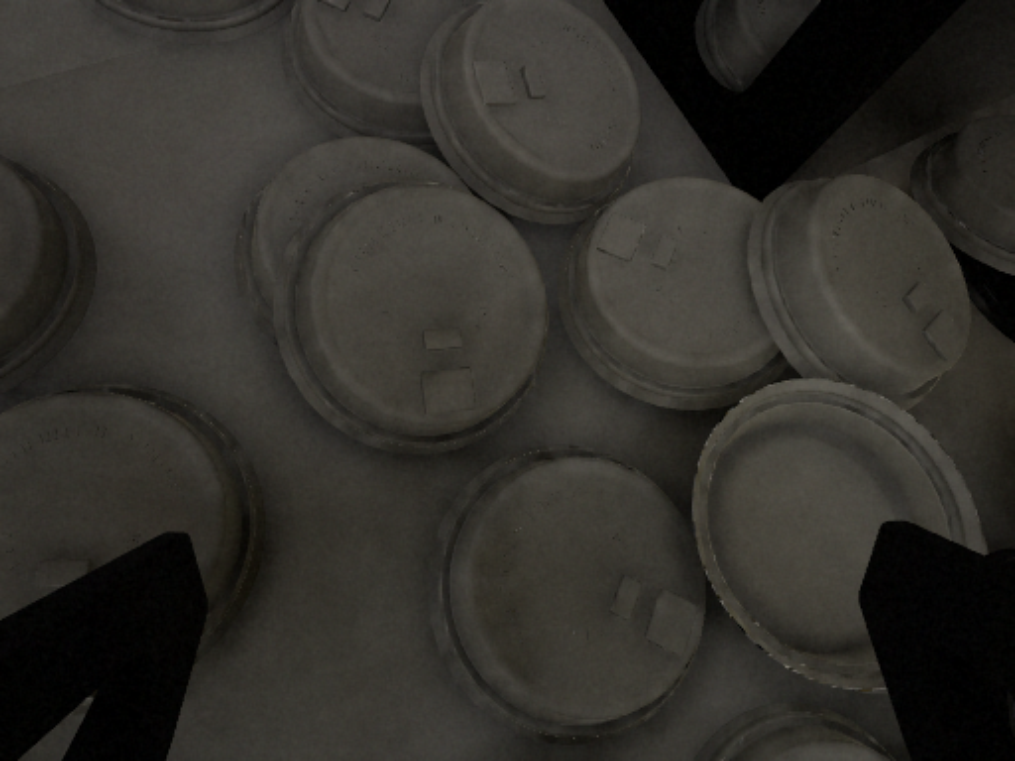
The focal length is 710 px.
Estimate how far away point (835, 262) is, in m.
0.21
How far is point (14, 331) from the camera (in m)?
0.19
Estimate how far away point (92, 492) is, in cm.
17.3
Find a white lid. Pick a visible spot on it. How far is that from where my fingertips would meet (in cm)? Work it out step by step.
Where the fingertips would meet: pixel (529, 563), depth ≈ 9.4 cm
White lid: pixel (550, 617), depth ≈ 18.8 cm
Forward = object depth - fingertip depth = 18.8 - 9.4 = 9.4 cm
Right of the fingertips ≈ 0.8 cm
Down from the fingertips ≈ 3.8 cm
Straight-line distance = √(forward² + right² + down²) = √(9.4² + 0.8² + 3.8²) = 10.2 cm
